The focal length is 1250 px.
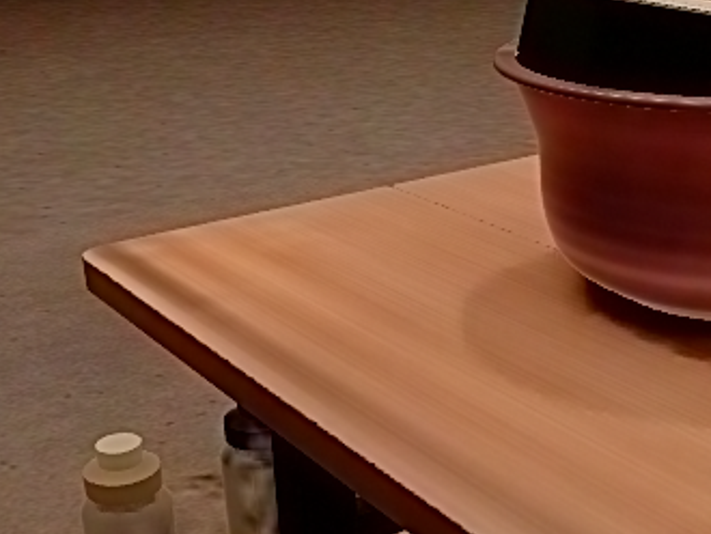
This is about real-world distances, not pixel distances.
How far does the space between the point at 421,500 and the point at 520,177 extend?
29.3 cm

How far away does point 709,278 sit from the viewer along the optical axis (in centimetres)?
36.7

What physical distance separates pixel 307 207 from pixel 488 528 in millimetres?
273

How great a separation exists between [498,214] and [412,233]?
0.139 feet

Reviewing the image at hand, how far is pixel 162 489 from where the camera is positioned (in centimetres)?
104.0

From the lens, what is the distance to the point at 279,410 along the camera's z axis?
362 mm

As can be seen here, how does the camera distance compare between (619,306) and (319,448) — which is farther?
(619,306)

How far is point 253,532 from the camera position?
110.5cm

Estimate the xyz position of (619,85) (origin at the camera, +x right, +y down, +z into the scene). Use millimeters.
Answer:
(77, -53, 363)

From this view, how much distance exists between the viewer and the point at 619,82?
36.3 cm

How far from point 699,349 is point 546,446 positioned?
3.17 inches

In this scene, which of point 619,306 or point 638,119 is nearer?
point 638,119

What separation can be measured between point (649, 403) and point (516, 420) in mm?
39

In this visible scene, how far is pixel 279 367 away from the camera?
380mm

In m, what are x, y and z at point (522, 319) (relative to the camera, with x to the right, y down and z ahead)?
(0.054, 0.017, 0.407)

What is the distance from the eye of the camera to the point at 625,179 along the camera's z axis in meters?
0.369

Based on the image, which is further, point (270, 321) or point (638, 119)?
point (270, 321)

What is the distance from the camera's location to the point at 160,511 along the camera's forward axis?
3.352 feet

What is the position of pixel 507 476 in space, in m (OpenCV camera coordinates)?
(0.038, 0.052, 0.308)

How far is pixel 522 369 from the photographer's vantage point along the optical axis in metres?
0.369

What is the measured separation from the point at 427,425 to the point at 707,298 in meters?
0.099
